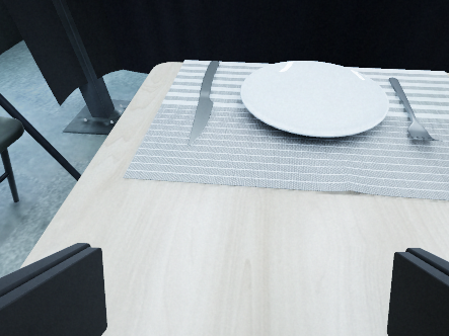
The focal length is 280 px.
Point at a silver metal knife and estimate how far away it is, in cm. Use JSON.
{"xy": [204, 97], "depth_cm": 40.9}
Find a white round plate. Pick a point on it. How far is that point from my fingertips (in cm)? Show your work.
Where the fingertips would meet: at (246, 292), depth ≈ 7.1 cm
White round plate: at (307, 99), depth ≈ 39.7 cm
Ahead = object depth − fingertip depth = 39.7 − 7.1 = 32.6 cm
Right of the fingertips ≈ 9.0 cm
Down from the fingertips ≈ -16.4 cm
Total distance = √(ahead² + right² + down²) = √(32.6² + 9.0² + (-16.4)²) = 37.6 cm
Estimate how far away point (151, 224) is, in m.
0.267
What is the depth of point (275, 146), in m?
0.343
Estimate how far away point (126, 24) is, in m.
1.263
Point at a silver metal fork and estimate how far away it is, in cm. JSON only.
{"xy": [419, 130], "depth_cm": 36.0}
